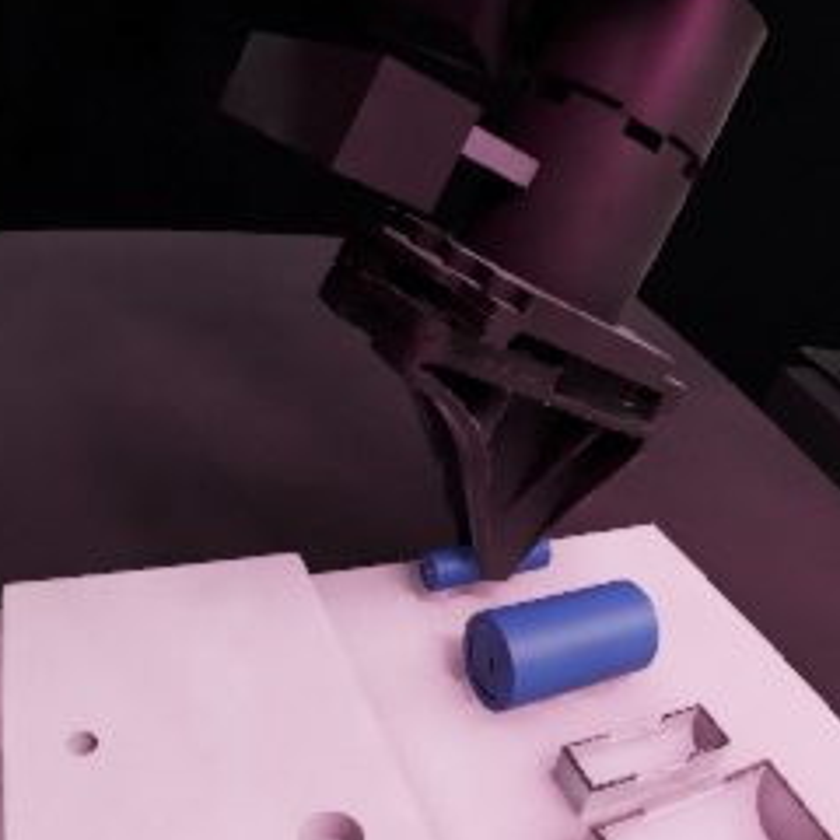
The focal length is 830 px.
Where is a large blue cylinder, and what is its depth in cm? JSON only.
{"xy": [551, 659], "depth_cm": 23.8}
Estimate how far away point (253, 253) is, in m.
0.682
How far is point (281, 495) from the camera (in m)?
0.364
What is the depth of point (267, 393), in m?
0.451
